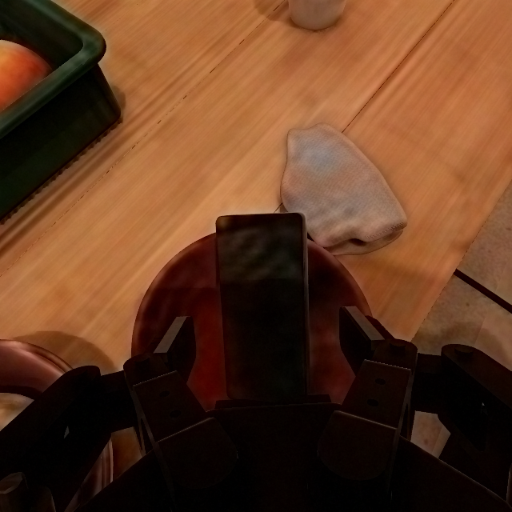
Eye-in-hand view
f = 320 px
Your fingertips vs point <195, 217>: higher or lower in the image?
lower
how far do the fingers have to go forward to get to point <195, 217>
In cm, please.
14.1 cm
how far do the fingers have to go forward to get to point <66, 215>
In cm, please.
15.0 cm
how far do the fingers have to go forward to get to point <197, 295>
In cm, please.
7.9 cm
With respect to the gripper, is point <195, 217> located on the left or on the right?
left
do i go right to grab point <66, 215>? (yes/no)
no
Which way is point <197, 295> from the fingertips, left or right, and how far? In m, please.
left: 0.048 m
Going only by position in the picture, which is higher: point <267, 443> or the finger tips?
the finger tips
